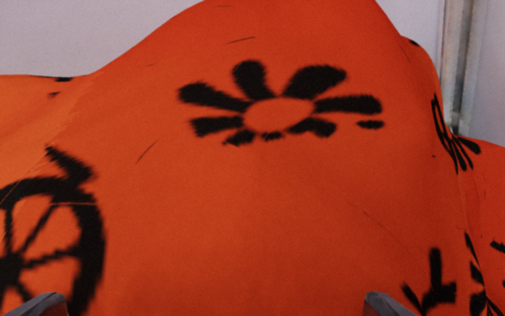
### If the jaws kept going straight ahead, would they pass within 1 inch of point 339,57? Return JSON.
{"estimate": false}

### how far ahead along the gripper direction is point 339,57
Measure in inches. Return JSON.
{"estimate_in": 5.0}

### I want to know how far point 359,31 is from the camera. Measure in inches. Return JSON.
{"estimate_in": 10.3}

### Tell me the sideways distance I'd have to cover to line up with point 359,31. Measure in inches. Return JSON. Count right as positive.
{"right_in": 2.5}

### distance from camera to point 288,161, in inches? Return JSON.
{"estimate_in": 8.0}

